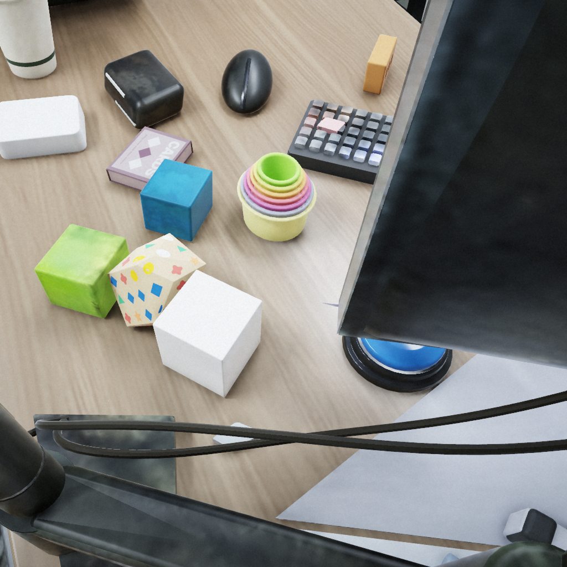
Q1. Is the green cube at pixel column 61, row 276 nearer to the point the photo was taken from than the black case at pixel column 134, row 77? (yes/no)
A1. Yes.

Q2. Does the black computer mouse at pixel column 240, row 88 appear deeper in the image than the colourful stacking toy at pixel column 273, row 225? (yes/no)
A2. Yes.

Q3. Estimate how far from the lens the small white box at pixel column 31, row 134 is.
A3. About 57 cm.

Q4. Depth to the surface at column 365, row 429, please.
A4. About 35 cm.

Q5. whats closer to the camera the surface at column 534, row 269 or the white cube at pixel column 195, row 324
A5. The surface at column 534, row 269.

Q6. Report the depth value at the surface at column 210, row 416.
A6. About 41 cm.

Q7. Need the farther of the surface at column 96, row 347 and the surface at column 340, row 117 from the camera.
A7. The surface at column 340, row 117.

